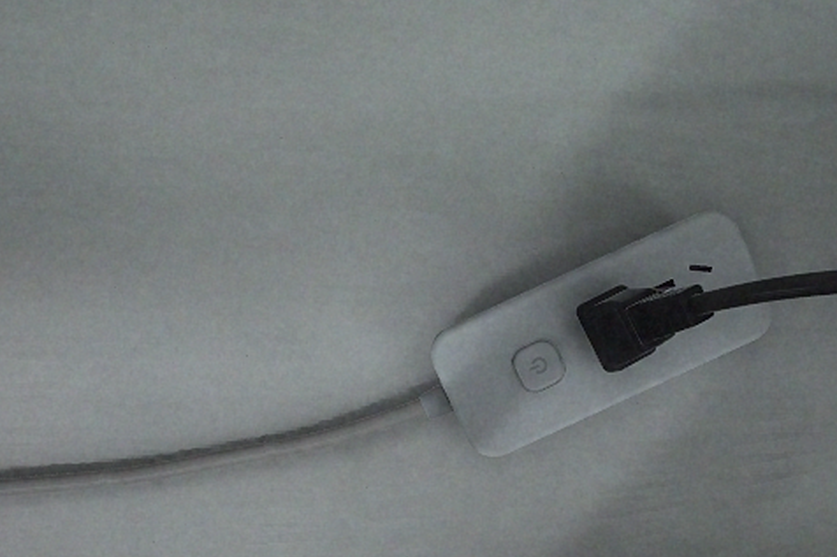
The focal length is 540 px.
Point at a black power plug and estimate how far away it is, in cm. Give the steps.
Location: (633, 313)
Edge pixels: (633, 288), (661, 344)
Span in pixels = √((661 − 633)² + (344 − 288)²) = 63 px
Actual span ≈ 2.0 cm
Distance from the camera = focal length × actual span ÷ span in pixels = 540 × 2.0 ÷ 63 = 17.1 cm
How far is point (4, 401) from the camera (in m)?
0.214
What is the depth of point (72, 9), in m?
0.208
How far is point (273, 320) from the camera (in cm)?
21.5
